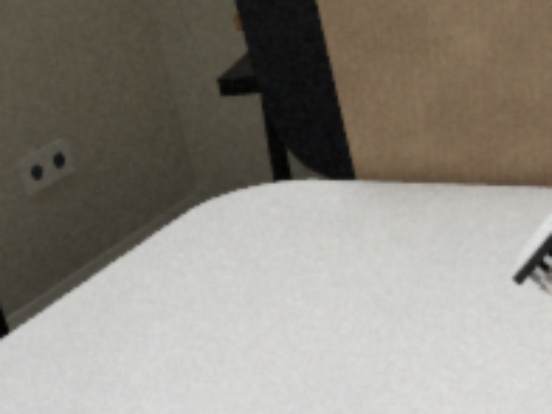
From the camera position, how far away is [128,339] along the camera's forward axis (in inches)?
28.90

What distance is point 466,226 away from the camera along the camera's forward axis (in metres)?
0.804

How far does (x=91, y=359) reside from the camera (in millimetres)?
717

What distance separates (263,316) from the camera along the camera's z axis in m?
0.727

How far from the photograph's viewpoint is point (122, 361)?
0.705 metres

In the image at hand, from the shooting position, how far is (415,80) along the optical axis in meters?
0.866
